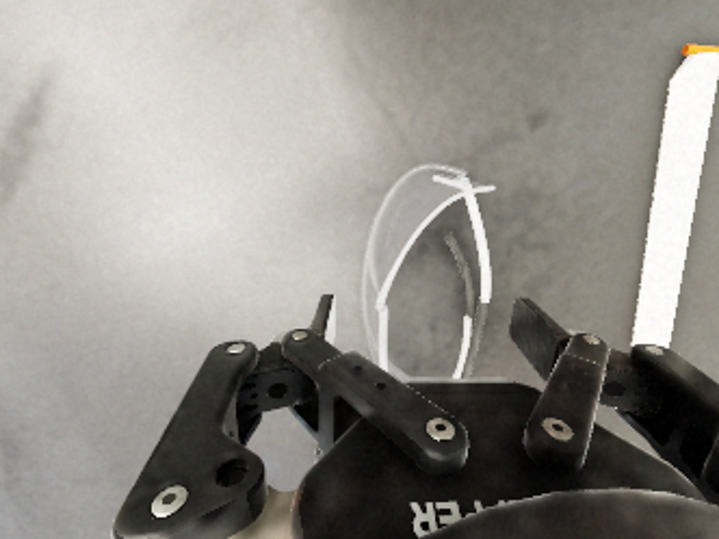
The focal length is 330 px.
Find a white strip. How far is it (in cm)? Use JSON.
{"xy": [683, 135], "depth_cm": 17.9}
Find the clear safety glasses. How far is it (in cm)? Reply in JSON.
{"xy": [410, 195], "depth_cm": 15.8}
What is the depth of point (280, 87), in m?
0.170
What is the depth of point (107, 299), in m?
0.200
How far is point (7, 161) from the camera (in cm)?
17.6
